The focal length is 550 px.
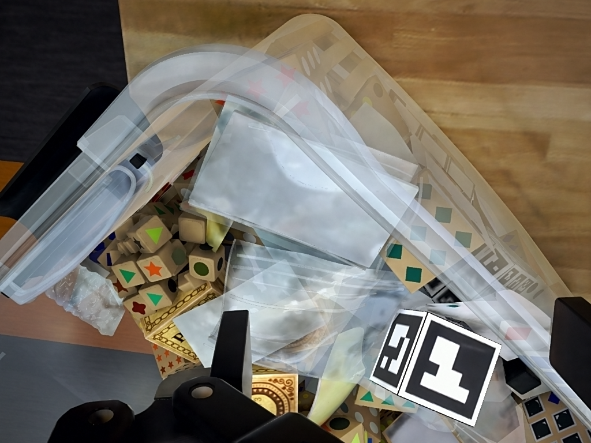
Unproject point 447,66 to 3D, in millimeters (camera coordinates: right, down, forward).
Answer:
(125, -128, 454)

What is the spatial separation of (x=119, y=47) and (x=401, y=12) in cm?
95.7

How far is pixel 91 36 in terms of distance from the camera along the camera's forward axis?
1.23m

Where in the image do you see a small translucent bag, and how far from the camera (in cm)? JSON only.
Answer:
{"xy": [92, 308], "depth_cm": 36.4}

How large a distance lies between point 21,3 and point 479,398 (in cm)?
128.0

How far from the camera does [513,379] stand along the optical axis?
1.319 ft

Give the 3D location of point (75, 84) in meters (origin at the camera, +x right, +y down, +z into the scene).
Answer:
(-0.517, -0.323, 1.294)

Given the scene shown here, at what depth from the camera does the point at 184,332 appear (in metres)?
0.38

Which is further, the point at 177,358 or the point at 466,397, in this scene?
the point at 177,358

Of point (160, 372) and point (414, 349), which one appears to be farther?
point (160, 372)

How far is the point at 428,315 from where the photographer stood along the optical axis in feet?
1.14

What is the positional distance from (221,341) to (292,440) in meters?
0.05

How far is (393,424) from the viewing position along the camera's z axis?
49.1cm

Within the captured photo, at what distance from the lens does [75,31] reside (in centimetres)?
123.3

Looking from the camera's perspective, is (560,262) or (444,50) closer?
(444,50)

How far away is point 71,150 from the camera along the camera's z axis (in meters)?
0.29

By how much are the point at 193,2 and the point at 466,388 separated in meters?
0.36

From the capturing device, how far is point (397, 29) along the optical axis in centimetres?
44.5
